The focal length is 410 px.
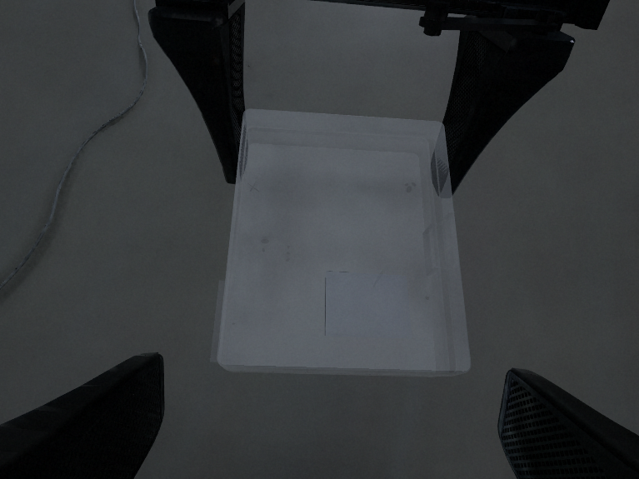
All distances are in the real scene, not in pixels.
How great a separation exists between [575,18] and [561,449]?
143 mm

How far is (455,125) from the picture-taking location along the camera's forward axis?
175 mm

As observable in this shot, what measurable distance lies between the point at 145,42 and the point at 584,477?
369 millimetres

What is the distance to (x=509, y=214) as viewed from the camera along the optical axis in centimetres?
29.2

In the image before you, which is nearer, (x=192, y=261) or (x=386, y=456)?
(x=386, y=456)

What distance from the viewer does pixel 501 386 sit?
24.8 centimetres

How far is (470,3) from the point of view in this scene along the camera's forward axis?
0.145 meters

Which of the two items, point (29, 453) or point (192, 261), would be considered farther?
point (192, 261)

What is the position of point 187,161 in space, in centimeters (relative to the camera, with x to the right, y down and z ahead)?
(-9.2, -5.5, 28.8)

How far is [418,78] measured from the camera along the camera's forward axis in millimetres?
332

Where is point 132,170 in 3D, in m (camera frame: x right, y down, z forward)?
(-0.128, -0.047, 0.282)

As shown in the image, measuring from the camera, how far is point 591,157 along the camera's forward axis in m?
0.316

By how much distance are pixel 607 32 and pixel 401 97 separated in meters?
0.213

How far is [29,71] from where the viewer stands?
306mm

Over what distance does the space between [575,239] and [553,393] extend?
23.0cm

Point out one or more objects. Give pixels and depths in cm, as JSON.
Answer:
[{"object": "white rectangular case", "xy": [298, 252], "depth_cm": 15.5}, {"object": "thin cable", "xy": [38, 240], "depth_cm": 24.9}]

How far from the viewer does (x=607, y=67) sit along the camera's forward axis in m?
0.353
